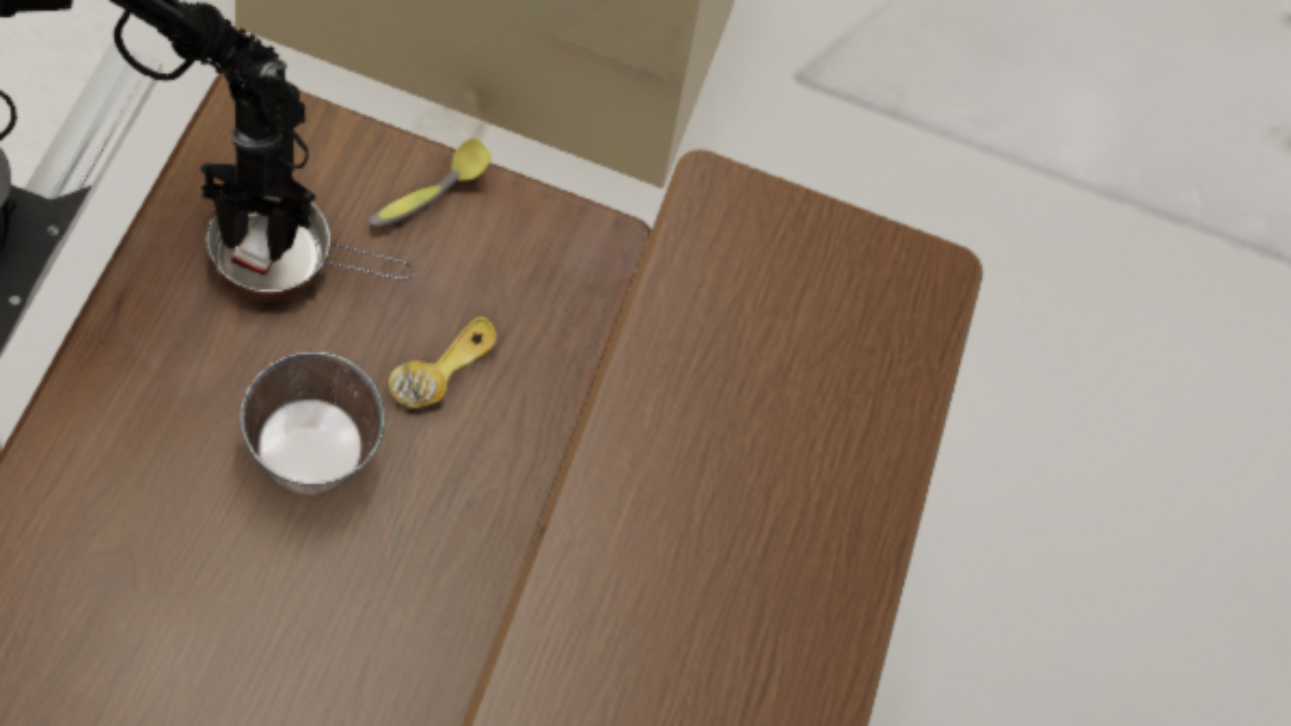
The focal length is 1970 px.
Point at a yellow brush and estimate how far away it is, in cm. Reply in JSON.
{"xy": [404, 381], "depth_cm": 159.9}
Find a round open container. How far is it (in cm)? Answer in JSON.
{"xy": [318, 428], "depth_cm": 157.1}
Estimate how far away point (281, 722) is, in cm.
144.0
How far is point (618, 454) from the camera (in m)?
1.454
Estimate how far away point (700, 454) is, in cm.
146.4
